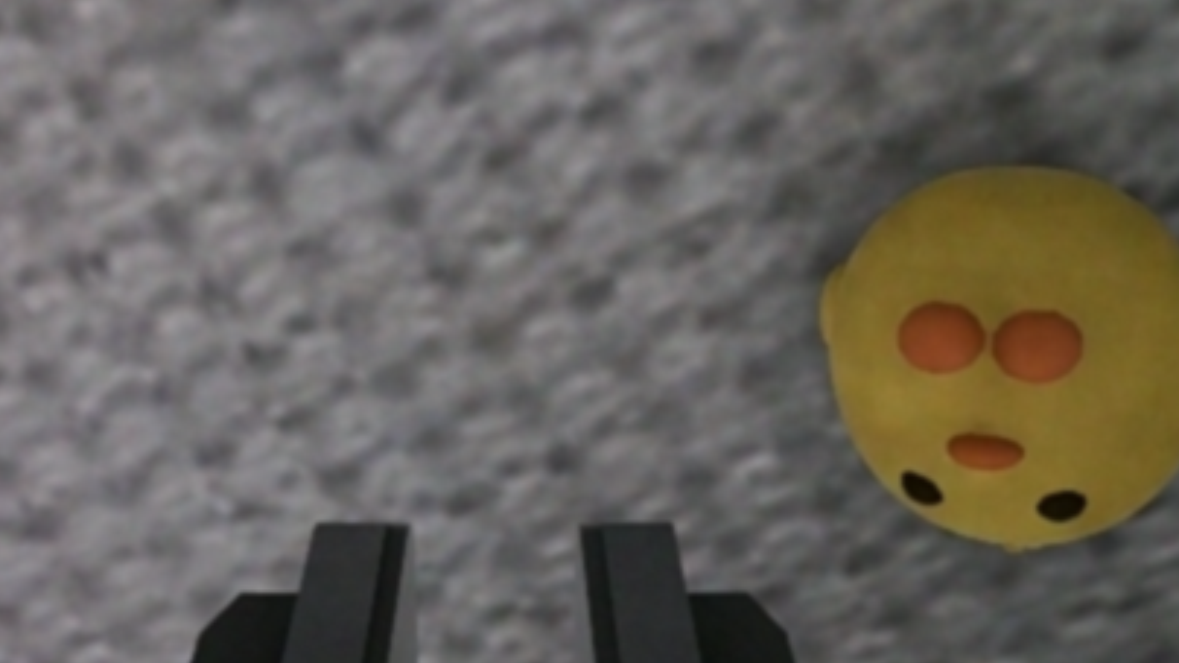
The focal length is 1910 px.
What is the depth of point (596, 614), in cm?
12.3
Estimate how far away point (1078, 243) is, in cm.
16.1
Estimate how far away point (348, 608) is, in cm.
12.4
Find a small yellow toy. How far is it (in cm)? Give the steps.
Pixel: (1052, 389)
Opposite edges: (872, 227), (1169, 476)
Apparent size = √((1169 − 872)² + (476 − 227)²) = 388 px
Actual size ≈ 3.4 cm
Depth = focal length × actual size ÷ apparent size = 1910 × 3.4 ÷ 388 = 16.7 cm
